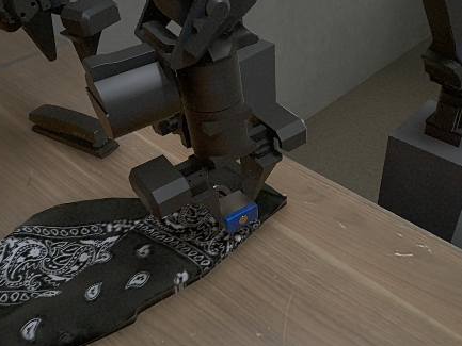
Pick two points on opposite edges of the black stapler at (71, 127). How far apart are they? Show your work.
Physical size ≈ 15.2 cm
Edge pixels: (31, 111), (119, 147)
Size in the image = sqrt((119 - 31)^2 + (147 - 111)^2) = 95 px
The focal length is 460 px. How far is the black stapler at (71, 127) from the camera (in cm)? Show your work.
Distance = focal length * physical size / size in the image = 460 * 15.2 / 95 = 73.6 cm
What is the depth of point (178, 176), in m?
0.438
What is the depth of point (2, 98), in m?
0.832
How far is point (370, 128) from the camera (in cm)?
225.7
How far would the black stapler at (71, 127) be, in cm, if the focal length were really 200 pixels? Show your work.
Distance = focal length * physical size / size in the image = 200 * 15.2 / 95 = 32.0 cm
